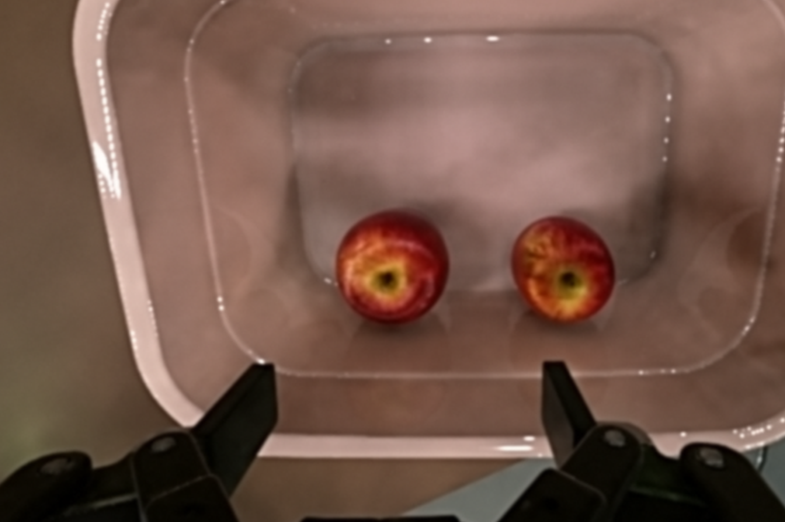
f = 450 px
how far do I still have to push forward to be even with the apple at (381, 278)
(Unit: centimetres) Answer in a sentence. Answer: Looking down the gripper's axis, the fingertips are behind the apple at (381, 278) by 12.4 centimetres.
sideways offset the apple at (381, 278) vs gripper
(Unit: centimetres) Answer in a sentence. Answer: For the fingers to line up with the apple at (381, 278), the hand should shift 3.1 centimetres left.
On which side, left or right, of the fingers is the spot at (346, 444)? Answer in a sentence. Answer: The spot at (346, 444) lies to the gripper's left.
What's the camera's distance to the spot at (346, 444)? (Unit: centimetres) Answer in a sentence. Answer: In camera coordinates, the spot at (346, 444) has a depth of 21.4 centimetres.
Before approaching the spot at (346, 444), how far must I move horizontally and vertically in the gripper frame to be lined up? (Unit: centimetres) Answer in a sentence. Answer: The in-plane displacement from the gripper axis to the spot at (346, 444) amounts to 3.7 centimetres left and 6.3 centimetres down.
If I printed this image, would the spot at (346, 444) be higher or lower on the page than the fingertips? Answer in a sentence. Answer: In the image, the spot at (346, 444) appears lower than the fingertips.
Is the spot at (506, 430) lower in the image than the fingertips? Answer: Yes.
